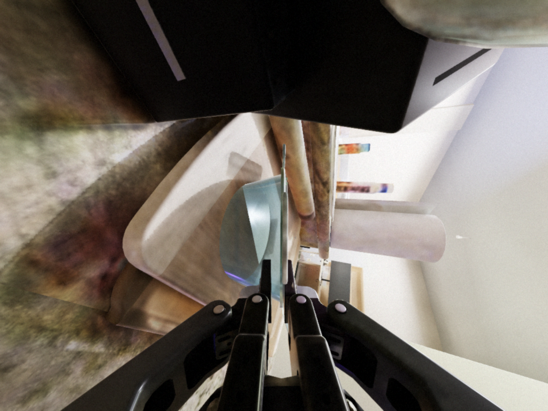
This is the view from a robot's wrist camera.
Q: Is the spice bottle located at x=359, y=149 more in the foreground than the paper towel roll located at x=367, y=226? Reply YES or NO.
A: NO
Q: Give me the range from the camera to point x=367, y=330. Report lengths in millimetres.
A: about 68 mm
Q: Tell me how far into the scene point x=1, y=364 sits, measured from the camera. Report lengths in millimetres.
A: about 73 mm
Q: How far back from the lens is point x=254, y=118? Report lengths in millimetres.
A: about 195 mm
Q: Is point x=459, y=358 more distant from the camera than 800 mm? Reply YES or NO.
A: YES
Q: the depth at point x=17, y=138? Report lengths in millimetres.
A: about 73 mm
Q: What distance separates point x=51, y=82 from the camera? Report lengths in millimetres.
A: about 81 mm
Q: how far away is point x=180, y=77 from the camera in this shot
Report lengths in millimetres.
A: about 88 mm
